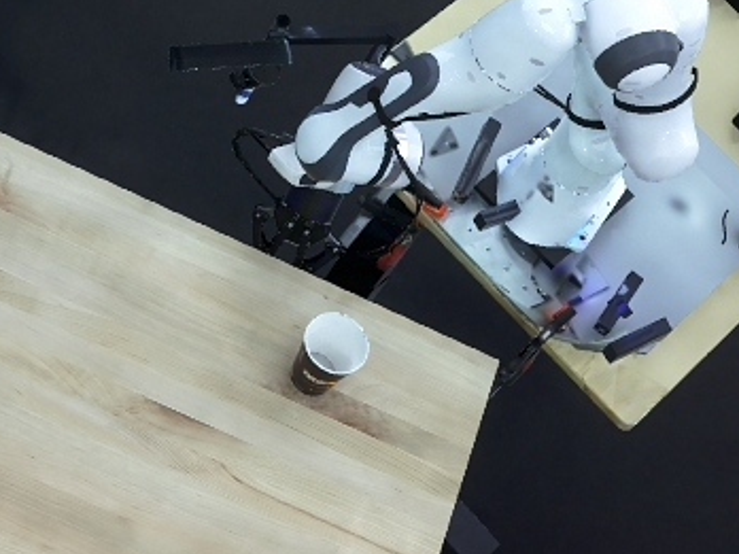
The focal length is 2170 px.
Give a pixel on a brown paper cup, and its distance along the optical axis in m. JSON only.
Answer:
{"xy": [323, 366], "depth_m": 2.951}

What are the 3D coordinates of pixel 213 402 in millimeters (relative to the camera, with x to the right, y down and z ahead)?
(-207, 166, 2882)

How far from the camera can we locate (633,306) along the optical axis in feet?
10.832

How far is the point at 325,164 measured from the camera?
281.2cm

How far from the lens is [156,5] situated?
4.205 meters

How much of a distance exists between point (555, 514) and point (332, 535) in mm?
1217

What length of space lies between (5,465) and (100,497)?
12.8 centimetres

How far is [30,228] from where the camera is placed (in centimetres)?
290.5

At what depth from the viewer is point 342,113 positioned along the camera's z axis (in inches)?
110.06

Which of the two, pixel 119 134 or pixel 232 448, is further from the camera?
pixel 119 134

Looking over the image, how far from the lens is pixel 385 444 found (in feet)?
9.650

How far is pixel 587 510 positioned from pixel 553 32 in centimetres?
158.3

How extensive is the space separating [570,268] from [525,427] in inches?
32.50

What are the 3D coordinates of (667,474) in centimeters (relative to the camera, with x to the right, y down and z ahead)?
(56.3, 37.3, 412.5)

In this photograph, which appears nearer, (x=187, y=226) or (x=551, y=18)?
(x=551, y=18)

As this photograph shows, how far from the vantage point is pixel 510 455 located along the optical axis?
402.7cm

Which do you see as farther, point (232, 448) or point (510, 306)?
point (510, 306)

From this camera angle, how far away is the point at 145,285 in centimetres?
292.5
